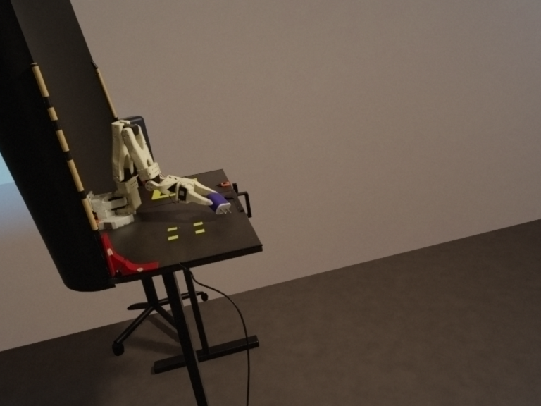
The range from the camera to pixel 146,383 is 1.38 metres.
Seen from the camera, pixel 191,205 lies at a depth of 0.99 metres.
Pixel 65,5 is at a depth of 0.99 metres.
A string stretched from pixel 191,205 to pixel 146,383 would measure 0.82 metres.
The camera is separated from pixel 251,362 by 1.42 metres.
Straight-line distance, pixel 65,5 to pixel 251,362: 1.33 metres.
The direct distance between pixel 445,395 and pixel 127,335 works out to 1.22 metres.
